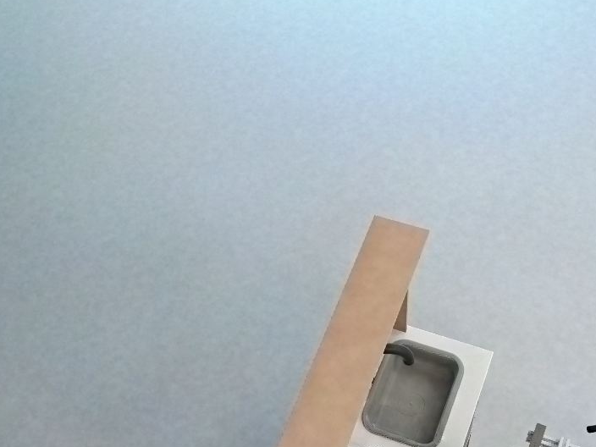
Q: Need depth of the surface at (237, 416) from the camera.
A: ~2.85 m
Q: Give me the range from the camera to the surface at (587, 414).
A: ~2.77 m
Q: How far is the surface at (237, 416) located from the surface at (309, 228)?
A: ~0.71 m
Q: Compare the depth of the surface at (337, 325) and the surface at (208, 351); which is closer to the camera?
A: the surface at (337, 325)
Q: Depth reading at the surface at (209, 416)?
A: ~2.85 m
